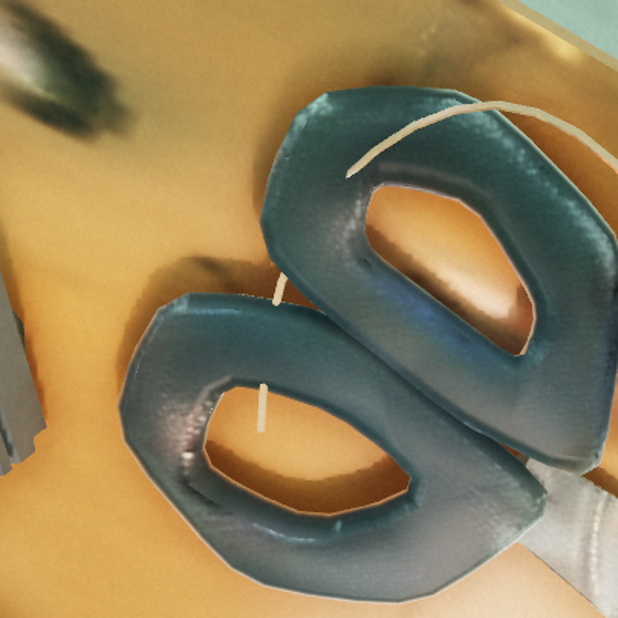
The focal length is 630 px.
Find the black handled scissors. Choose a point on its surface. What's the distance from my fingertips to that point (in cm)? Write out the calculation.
Where the fingertips would meet: at (337, 334), depth ≈ 8.2 cm
Black handled scissors: at (355, 367), depth ≈ 8.0 cm
Ahead = object depth - fingertip depth = 8.0 - 8.2 = -0.2 cm
Right of the fingertips ≈ 0.2 cm
Down from the fingertips ≈ 0.4 cm
Distance = √(ahead² + right² + down²) = √((-0.2)² + 0.2² + 0.4²) = 0.5 cm
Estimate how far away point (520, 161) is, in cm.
7.7
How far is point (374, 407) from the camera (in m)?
0.08
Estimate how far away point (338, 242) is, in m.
0.08
